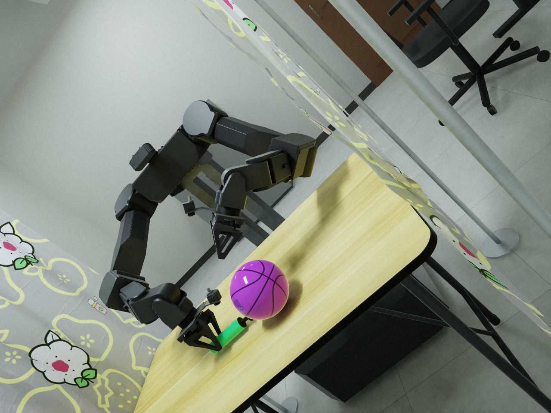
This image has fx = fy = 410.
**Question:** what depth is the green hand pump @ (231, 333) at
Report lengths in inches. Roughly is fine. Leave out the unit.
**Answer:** 39

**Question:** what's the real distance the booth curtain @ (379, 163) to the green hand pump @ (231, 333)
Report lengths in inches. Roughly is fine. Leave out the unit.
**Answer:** 21

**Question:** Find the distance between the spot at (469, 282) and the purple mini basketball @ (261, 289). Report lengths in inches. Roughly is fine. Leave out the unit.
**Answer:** 41

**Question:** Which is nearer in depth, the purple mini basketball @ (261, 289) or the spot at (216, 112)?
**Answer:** purple mini basketball @ (261, 289)

